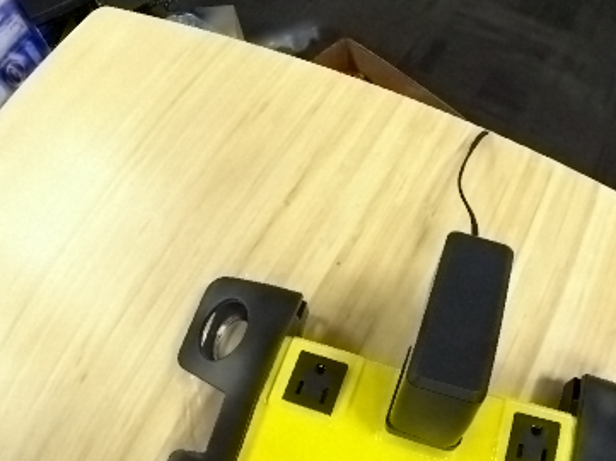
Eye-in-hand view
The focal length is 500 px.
What size is the black power adapter @ 478,287 along its longest edge?
0.093 m

How far from the camera would you say the black power adapter @ 478,287 is?
0.192 m

